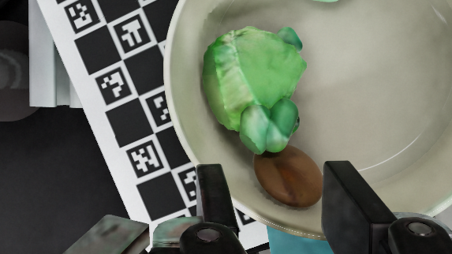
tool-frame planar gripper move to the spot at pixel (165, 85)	Left by 2.9 cm, then up by 1.4 cm.
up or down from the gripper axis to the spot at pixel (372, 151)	Down.
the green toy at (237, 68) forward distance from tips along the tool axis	8.6 cm.
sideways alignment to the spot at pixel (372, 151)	Right by 6.5 cm.
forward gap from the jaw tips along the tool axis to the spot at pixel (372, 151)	9.7 cm.
